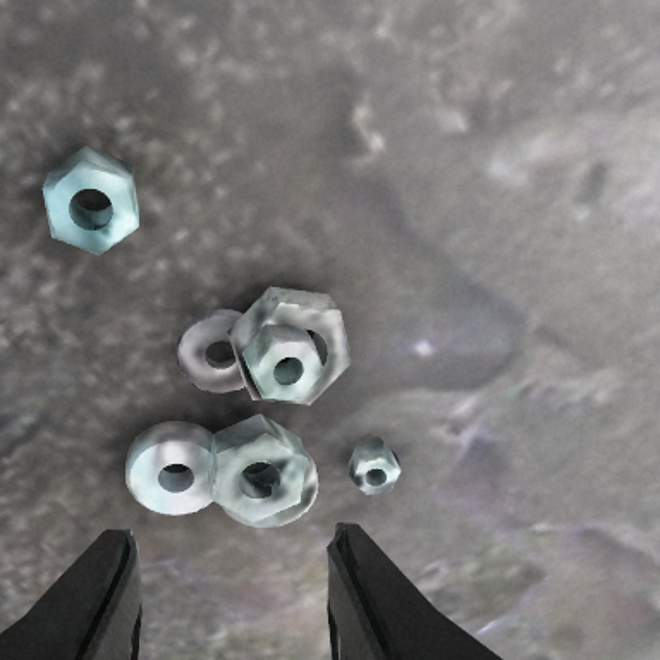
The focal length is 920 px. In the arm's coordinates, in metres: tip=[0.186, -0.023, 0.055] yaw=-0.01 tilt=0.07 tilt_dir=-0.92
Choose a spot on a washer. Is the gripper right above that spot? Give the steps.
Washer: pixel (181, 433)
Where the gripper would land: (227, 377)
Error right in the picture ~ -0.010 m
Error up in the picture ~ -0.012 m
Picture right, in the arm's axes = (cos(yaw), sin(yaw)) = (cos(-0.01), sin(-0.01)) = (1.000, -0.010)
Picture up, in the arm's axes = (-sin(yaw), cos(yaw)) = (0.010, 1.000)
Move = error right * picture right + error up * picture up = -0.010 * (1.000, -0.010) + (-0.012) * (0.010, 1.000) = (-0.010, -0.012) m
New position = tip + move = (0.186, -0.023) + (-0.010, -0.012) = (0.176, -0.035) m
Distance to move = sqrt((-0.010)**2 + (-0.012)**2) = 0.016 m
Lined up (within 0.02 m)? 0.016 < 0.02, so yes
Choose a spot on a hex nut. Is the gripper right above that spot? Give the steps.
Hex nut: pixel (238, 490)
Where the gripper would land: (227, 377)
Error right in the picture ~ 0.001 m
Error up in the picture ~ -0.020 m
Picture right, in the arm's axes = (cos(yaw), sin(yaw)) = (cos(-0.01), sin(-0.01)) = (1.000, -0.010)
Picture up, in the arm's axes = (-sin(yaw), cos(yaw)) = (0.010, 1.000)
Move = error right * picture right + error up * picture up = 0.001 * (1.000, -0.010) + (-0.020) * (0.010, 1.000) = (0.001, -0.020) m
New position = tip + move = (0.186, -0.023) + (0.001, -0.020) = (0.187, -0.043) m
Distance to move = sqrt(0.001**2 + (-0.020)**2) = 0.02002 m
Lined up (within 0.02 m)? 0.02002 >= 0.02, so no
